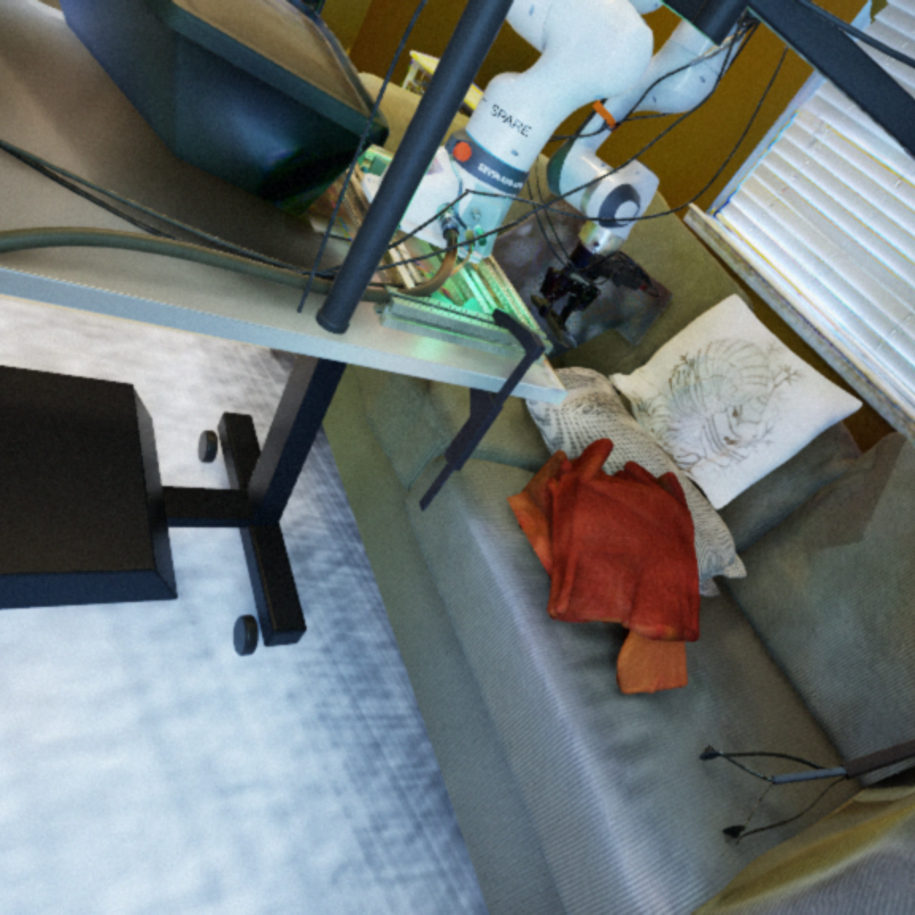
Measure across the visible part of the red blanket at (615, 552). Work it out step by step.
Physical size: about 41.9 cm
Opposite edges: (580, 454), (664, 689)
Size in pixels = sqrt((664 - 580)^2 + (689 - 454)^2) = 250 px
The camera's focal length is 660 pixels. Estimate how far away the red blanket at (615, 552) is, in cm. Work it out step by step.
Depth = focal length * physical size / size in pixels = 660 * 41.9 / 250 = 110.6 cm
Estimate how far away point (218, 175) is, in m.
0.83
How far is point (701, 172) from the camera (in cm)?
219.2
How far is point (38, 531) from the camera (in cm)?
97.3
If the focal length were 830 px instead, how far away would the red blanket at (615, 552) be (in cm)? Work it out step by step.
Depth = focal length * physical size / size in pixels = 830 * 41.9 / 250 = 139.1 cm
